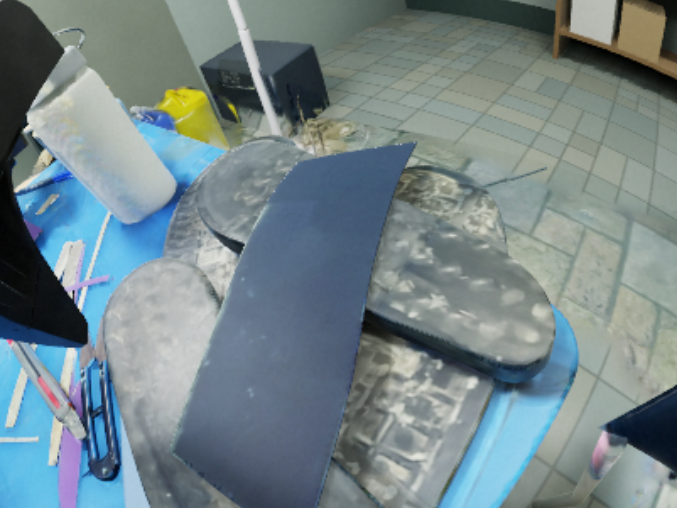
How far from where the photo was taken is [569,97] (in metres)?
1.242

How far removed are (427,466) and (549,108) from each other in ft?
4.658

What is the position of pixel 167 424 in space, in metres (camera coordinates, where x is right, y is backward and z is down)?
(-0.077, -0.150, 0.077)

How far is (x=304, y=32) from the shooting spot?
5.330 feet

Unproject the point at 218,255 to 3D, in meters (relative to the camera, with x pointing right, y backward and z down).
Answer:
(-0.077, -0.241, 0.000)

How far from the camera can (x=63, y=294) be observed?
10.3cm

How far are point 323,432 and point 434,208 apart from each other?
0.504 feet

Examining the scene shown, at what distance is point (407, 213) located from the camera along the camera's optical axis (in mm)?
214

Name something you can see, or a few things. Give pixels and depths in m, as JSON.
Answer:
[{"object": "dark grey shoe sole", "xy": [407, 294], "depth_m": 0.179}, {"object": "black thread snips", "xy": [90, 351], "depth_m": 0.210}, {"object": "dark rectangular sheet", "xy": [318, 260], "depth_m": 0.196}, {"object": "short purple strip", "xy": [66, 497], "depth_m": 0.146}]

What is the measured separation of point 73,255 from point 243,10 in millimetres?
1439

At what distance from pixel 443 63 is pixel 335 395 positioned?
1.693 m

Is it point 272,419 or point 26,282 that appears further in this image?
point 272,419

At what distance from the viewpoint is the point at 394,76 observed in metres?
1.463

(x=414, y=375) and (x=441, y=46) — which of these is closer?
(x=414, y=375)

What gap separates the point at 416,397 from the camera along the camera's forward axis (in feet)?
0.532

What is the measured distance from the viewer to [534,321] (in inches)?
6.27

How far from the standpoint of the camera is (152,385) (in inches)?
6.48

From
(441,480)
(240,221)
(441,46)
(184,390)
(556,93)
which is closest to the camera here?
(441,480)
